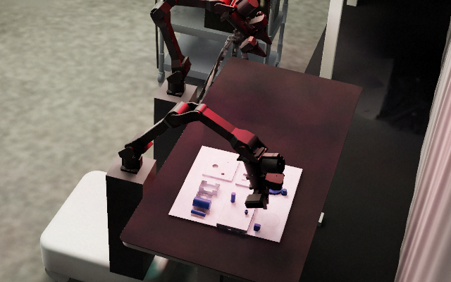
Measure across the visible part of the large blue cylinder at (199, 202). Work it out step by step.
Physical size ≈ 6.1 cm
Opposite edges: (193, 201), (210, 205)
Size in the image = sqrt((210 - 193)^2 + (205 - 201)^2) = 17 px
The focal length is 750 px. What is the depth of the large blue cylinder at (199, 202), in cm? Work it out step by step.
Distance = focal length * physical size / size in the image = 750 * 6.1 / 17 = 269.1 cm
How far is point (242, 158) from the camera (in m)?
2.39
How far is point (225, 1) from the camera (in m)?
2.74
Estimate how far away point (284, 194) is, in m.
2.62
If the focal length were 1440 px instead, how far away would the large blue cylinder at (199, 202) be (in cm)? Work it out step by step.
Distance = focal length * physical size / size in the image = 1440 * 6.1 / 17 = 516.7 cm
